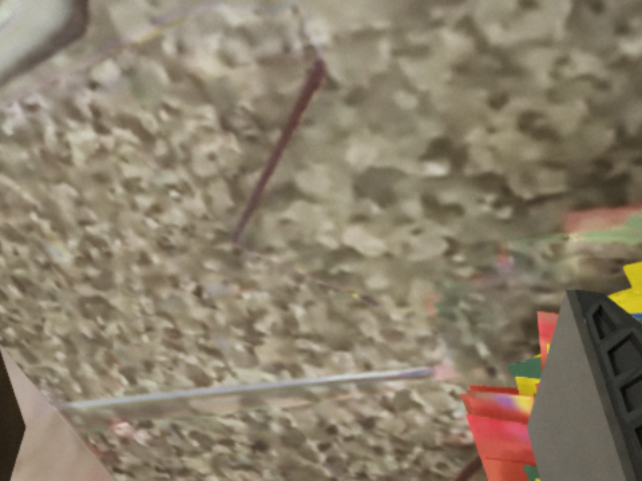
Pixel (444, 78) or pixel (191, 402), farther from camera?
Pixel (191, 402), it's more distant.
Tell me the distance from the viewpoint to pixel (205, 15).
Looks like 10.8 inches.
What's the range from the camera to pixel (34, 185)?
Somewhere near 13.4 inches.
